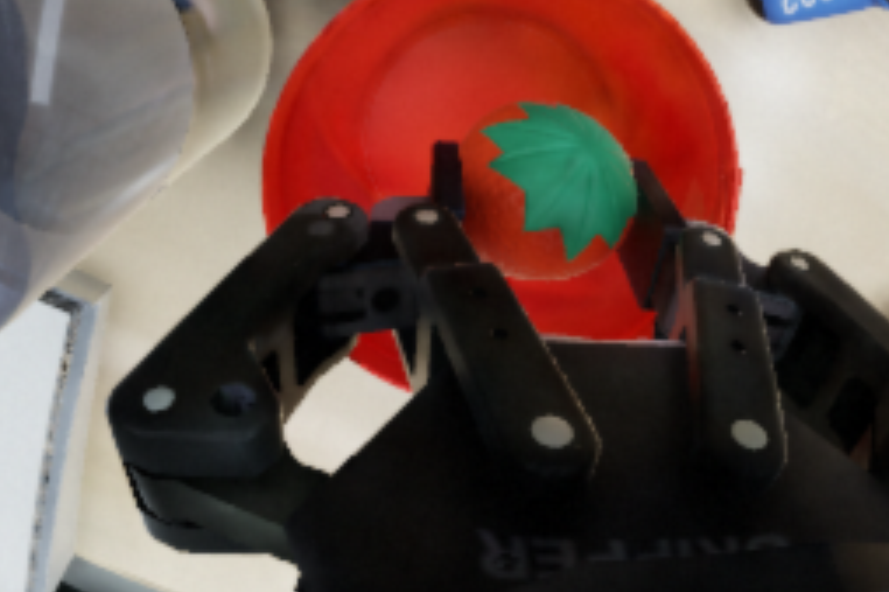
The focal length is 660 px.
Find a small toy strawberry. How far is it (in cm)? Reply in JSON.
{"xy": [547, 201], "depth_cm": 13.2}
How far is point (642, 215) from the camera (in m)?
0.141
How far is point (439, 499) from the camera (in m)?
0.072
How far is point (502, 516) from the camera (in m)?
0.070
